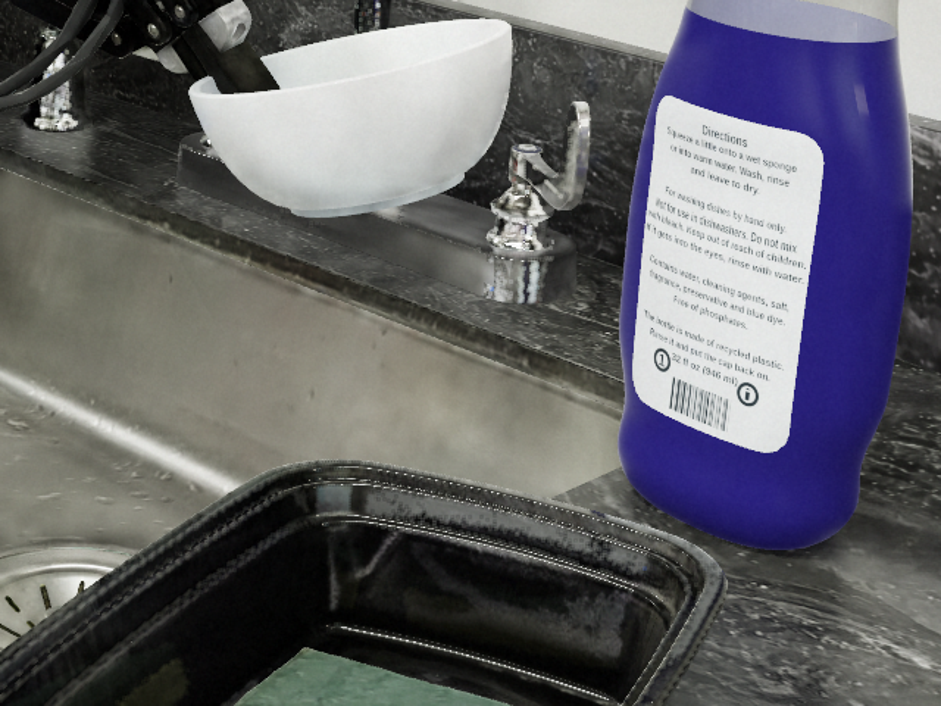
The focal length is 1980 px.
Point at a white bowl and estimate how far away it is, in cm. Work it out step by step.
Location: (425, 131)
Edge pixels: (216, 152), (508, 94)
Size in pixels = sqrt((508 - 216)**2 + (152 - 94)**2) = 298 px
Real size ~ 10.6 cm
Depth = focal length * real size / size in pixels = 1980 * 10.6 / 298 = 70.4 cm
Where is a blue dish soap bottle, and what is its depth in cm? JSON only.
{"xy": [752, 106], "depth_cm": 63.3}
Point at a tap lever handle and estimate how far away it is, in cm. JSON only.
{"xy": [575, 159], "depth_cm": 80.7}
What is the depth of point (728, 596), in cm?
65.4
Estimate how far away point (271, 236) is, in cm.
97.1
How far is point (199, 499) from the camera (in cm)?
100.7
